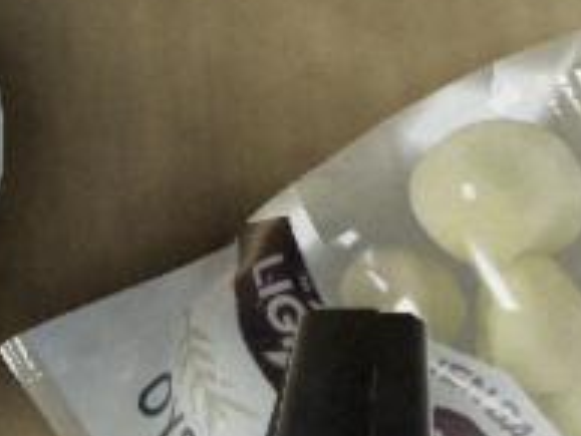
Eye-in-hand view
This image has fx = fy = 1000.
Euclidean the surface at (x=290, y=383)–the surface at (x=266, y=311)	0.05 m
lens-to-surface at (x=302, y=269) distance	0.12 m
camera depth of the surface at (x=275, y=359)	0.12 m
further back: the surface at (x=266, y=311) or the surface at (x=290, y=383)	The surface at (x=266, y=311)
